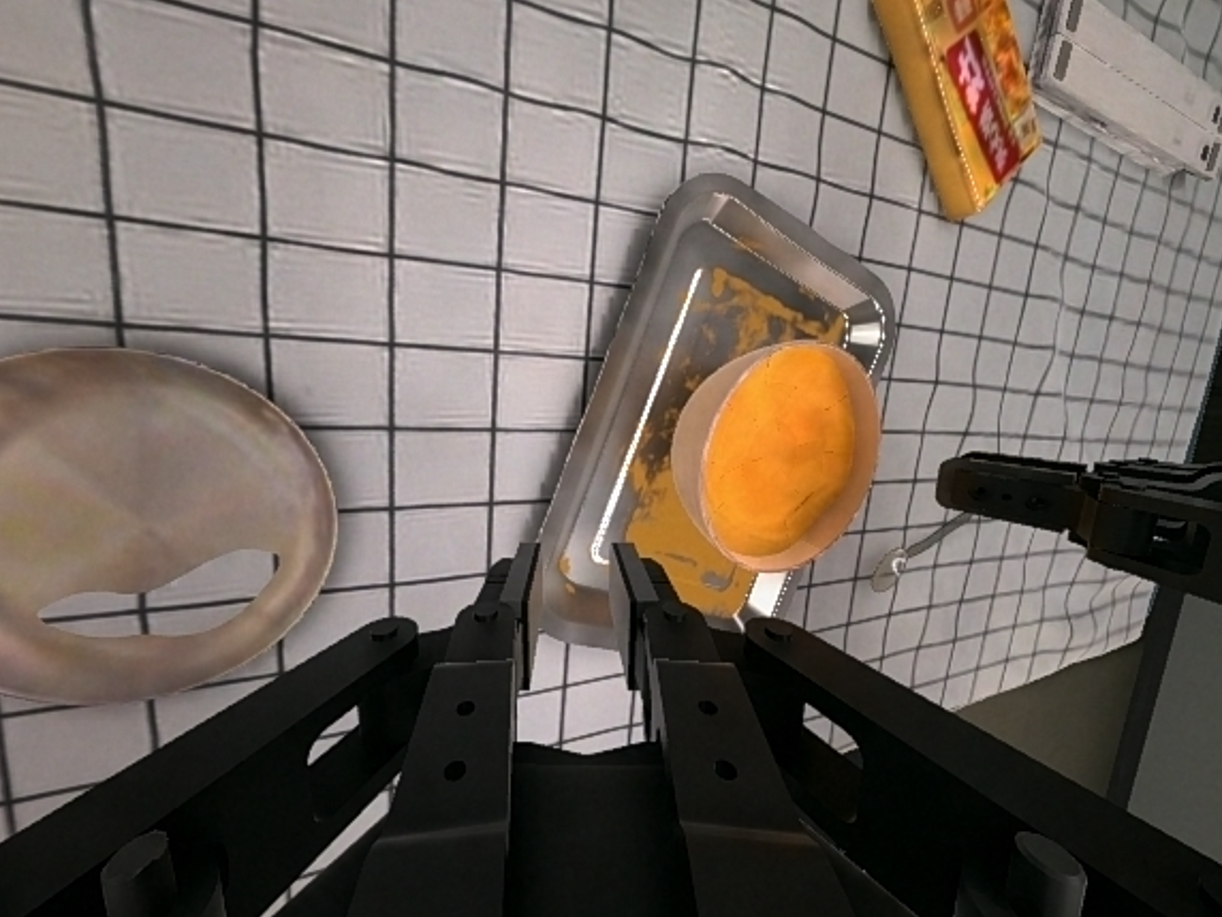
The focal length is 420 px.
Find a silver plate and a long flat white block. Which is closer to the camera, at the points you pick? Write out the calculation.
Silver plate: pixel (33, 514), depth: about 15.8 cm
Long flat white block: pixel (1088, 58), depth: about 30.1 cm
Comparison: 15.8 < 30.1
Answer: silver plate
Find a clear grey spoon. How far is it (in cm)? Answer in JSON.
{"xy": [891, 571], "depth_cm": 33.3}
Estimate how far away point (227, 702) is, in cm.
19.0
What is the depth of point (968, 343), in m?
0.328
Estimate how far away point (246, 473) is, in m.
0.179
